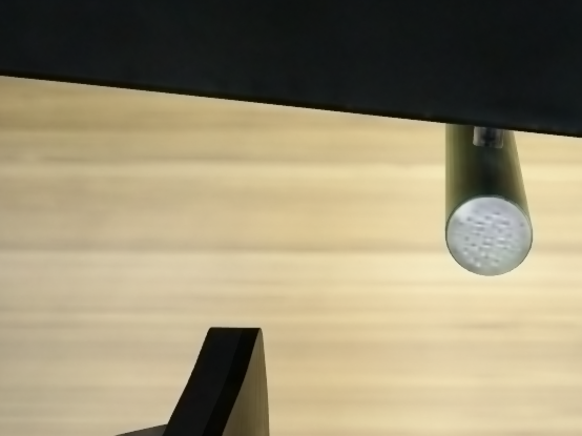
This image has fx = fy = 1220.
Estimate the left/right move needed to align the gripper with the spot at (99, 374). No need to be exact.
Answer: For the spot at (99, 374): 0.14 meters to the left.
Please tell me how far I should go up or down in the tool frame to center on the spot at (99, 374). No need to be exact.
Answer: The up/down offset of the spot at (99, 374) from the tool axis, in the gripper's frame, is 0.14 meters down.
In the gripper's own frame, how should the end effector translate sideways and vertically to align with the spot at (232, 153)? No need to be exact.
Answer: The sideways and vertical offset from the gripper's axis to the spot at (232, 153) is 0.08 meters to the left and 0.05 meters down.
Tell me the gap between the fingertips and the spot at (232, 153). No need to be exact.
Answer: The fingertips are 0.28 meters from the spot at (232, 153).
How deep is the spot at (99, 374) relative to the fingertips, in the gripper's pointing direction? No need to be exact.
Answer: Around 0.26 meters forward.
